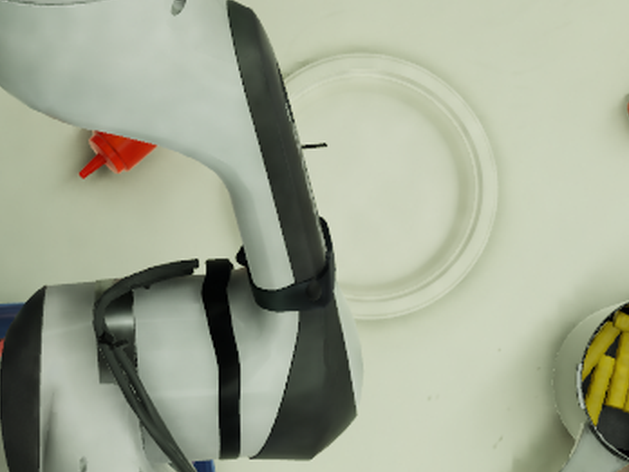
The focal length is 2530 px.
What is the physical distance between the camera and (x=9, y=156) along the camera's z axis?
5.463 ft

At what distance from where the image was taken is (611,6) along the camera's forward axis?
68.92 inches

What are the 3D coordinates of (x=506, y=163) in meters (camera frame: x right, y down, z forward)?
(0.131, -0.049, 1.724)

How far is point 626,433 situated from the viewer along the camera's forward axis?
171.3 centimetres

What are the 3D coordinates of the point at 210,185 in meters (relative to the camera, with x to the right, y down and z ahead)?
(-0.069, -0.034, 1.686)

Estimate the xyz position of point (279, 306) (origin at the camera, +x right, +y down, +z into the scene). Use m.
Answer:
(-0.017, 0.034, 1.232)

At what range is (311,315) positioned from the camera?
1238 mm

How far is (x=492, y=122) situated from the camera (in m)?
1.73

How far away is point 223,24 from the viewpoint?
1.15 m

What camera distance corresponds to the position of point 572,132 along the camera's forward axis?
5.691ft

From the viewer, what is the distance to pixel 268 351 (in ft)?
4.08

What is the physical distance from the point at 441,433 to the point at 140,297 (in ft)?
1.55

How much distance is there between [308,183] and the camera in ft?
3.99
